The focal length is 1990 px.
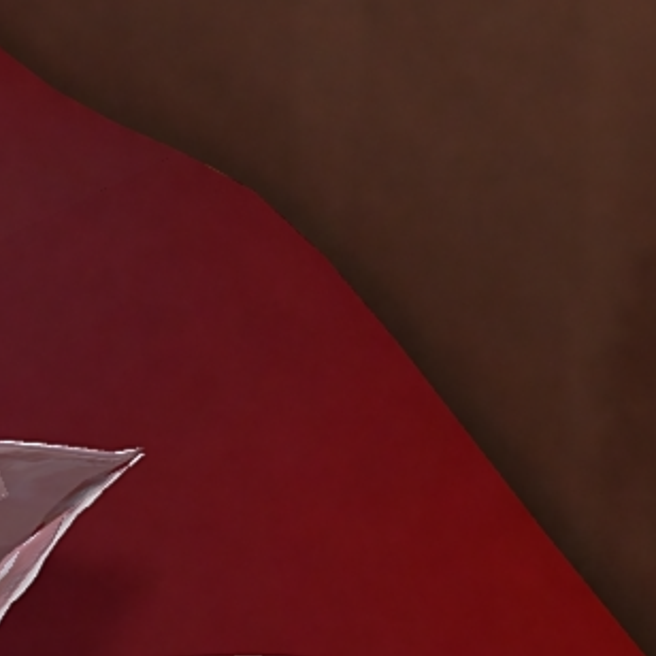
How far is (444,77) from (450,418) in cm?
10.3

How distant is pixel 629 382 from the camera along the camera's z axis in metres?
0.491

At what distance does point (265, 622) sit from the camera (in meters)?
0.508

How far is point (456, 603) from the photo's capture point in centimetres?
52.3

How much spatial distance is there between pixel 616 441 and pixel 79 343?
0.145 metres

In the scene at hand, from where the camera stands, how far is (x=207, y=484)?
0.522 m

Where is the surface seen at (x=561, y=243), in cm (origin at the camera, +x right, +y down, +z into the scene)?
(5.6, -2.1, 48.7)

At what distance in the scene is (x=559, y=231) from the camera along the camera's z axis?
486mm

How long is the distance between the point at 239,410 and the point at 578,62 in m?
0.142

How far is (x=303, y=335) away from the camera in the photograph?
1.811 ft

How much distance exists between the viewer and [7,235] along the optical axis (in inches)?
22.92

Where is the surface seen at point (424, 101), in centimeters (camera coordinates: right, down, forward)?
(2.5, -5.7, 50.5)

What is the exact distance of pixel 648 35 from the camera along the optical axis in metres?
0.428

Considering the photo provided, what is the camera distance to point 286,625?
1.669 feet

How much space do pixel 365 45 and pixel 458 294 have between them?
71mm

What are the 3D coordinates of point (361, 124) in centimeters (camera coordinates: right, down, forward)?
(0.9, -5.5, 53.3)

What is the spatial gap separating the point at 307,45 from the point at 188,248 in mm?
71

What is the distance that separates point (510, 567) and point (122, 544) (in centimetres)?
10.2
